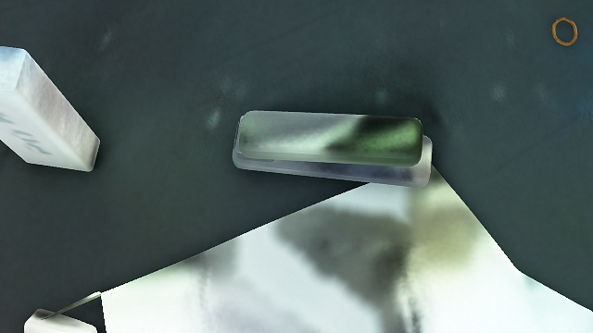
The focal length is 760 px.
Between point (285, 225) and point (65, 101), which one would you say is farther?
point (285, 225)

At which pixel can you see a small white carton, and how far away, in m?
[28,105], 0.364 m

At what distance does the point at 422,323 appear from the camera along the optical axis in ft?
1.38

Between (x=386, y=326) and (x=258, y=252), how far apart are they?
0.274 feet

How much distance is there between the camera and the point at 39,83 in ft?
1.22

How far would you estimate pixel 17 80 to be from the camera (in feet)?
1.14

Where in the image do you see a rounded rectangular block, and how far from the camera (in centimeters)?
(342, 154), 41.8 centimeters

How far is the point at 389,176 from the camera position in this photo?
17.29 inches

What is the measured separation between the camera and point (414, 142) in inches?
16.22

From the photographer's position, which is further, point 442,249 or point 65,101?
point 442,249

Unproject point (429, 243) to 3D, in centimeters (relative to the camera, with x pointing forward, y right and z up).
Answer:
(43.7, 7.7, -4.5)

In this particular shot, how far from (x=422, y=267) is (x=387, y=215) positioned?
36mm

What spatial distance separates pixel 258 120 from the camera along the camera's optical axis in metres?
0.43

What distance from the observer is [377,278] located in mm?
431

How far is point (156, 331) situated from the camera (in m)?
0.42

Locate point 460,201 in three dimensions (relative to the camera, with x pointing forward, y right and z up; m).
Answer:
(0.443, 0.096, -0.020)

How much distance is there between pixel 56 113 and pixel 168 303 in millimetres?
122

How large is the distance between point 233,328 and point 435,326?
0.369 ft
